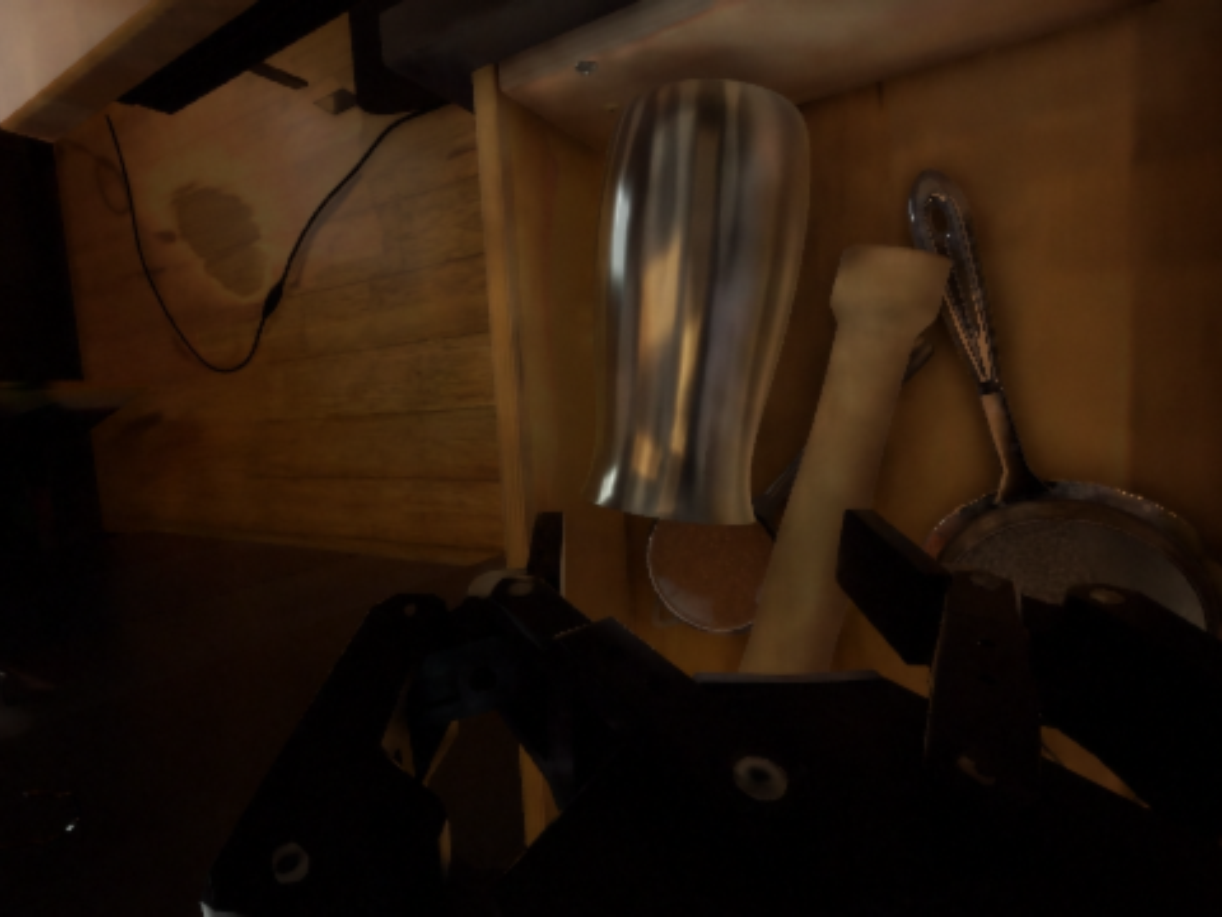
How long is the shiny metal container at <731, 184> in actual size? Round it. It's 6 inches long.
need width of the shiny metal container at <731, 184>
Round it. Close to 3 inches.
